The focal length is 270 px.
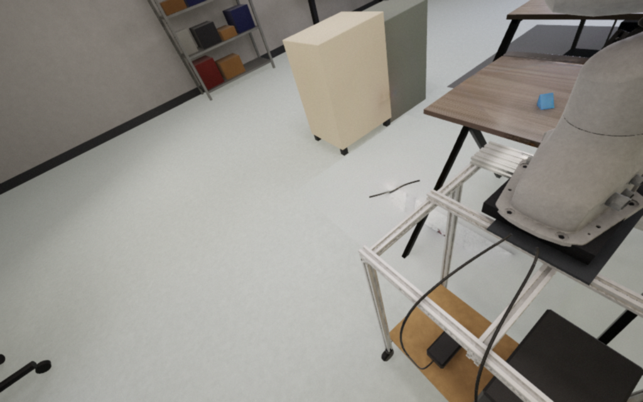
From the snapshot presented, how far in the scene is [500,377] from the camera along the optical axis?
0.372 meters

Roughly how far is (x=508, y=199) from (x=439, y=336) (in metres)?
0.562

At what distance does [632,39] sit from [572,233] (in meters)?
0.273

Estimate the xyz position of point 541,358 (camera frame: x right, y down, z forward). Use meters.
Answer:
(0.449, 0.323, 0.553)

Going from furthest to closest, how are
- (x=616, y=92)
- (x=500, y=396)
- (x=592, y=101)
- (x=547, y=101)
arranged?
1. (x=547, y=101)
2. (x=500, y=396)
3. (x=592, y=101)
4. (x=616, y=92)

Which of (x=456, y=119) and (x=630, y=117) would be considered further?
(x=456, y=119)

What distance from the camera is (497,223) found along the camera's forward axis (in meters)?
0.512

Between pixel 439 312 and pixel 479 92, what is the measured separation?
0.715 metres

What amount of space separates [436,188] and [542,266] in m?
0.733

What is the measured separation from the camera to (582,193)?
40.5 centimetres

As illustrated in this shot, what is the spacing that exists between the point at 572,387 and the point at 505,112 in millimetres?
633

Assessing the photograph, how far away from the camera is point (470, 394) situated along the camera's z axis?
772 millimetres

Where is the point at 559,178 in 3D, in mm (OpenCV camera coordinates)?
(371, -36, 423)

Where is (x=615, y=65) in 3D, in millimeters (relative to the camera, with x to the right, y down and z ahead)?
(373, -172, 344)

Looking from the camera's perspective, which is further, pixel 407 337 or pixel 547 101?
pixel 407 337

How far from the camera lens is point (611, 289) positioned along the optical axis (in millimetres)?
399

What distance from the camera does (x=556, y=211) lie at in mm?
426

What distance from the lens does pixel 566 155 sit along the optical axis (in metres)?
0.423

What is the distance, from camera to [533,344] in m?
0.573

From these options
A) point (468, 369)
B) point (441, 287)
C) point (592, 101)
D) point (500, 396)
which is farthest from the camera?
point (441, 287)

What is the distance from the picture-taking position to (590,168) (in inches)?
15.85

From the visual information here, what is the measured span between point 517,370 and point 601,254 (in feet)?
0.950

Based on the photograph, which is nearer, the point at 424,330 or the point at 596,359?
the point at 596,359
